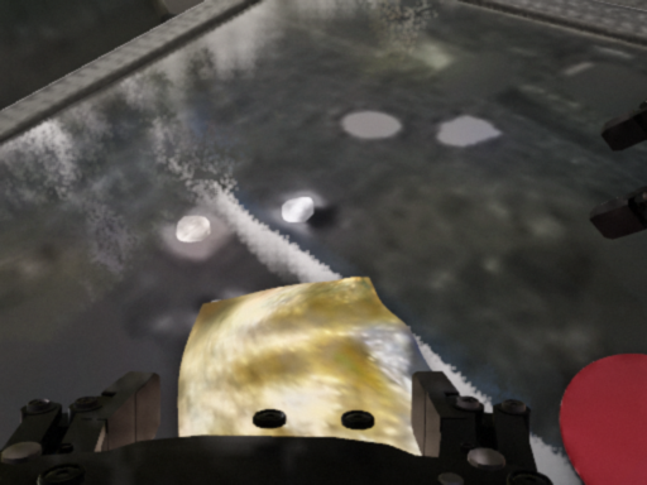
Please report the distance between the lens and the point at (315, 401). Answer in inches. 10.7 inches or so.
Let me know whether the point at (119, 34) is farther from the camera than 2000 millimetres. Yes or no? No
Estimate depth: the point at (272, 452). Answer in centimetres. It's roughly 9.0 centimetres from the lens.
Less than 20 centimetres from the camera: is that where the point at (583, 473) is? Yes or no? No
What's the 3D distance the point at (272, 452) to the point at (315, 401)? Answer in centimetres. approx 18.9 centimetres
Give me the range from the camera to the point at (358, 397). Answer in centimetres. The point at (358, 397) sits about 27.0 centimetres away.
